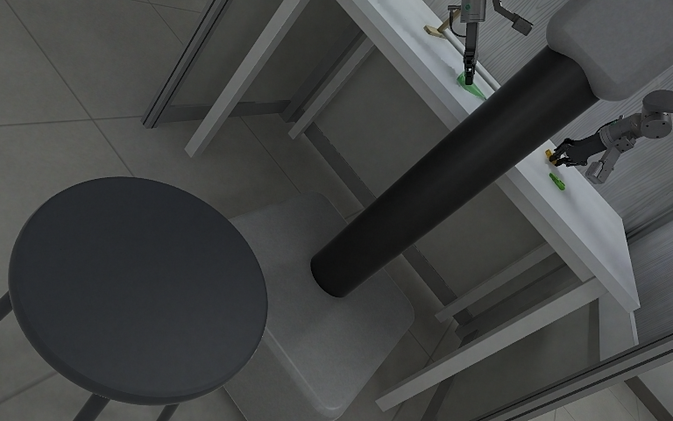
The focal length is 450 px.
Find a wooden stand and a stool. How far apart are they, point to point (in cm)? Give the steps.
Wooden stand: pixel (438, 32), depth: about 132.1 cm
Stool: pixel (170, 289), depth: about 56.2 cm
Gap in the image plane: about 80.5 cm
Depth gap = 132.1 - 56.2 = 75.9 cm
Straight-line distance = sqrt(gap in the image plane^2 + depth gap^2) = sqrt(80.5^2 + 75.9^2) = 110.6 cm
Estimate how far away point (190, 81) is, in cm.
136.2
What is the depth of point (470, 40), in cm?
106.7
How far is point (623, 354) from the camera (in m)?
0.903
